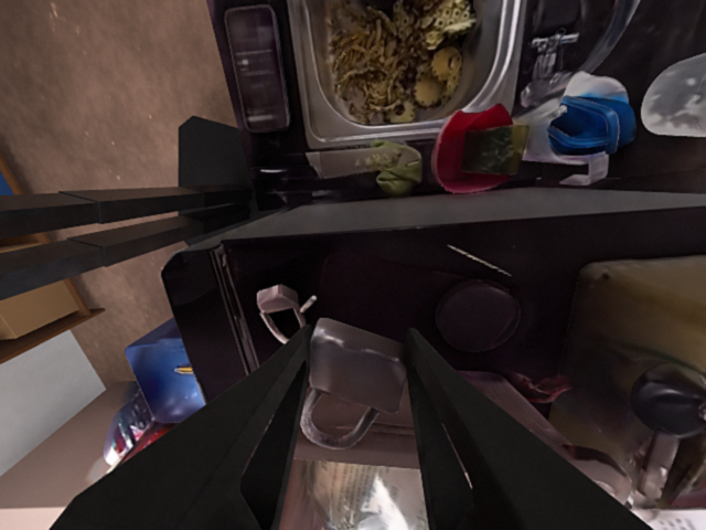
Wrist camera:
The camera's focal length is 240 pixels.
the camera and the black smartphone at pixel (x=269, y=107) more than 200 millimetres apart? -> yes
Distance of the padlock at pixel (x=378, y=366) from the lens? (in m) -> 0.10 metres
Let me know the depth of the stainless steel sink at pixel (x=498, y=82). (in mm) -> 396 millimetres
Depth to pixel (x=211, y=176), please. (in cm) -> 107 centimetres
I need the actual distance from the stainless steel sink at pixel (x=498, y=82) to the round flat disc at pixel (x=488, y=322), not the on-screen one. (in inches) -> 17 inches
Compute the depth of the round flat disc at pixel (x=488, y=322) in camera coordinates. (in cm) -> 20 centimetres
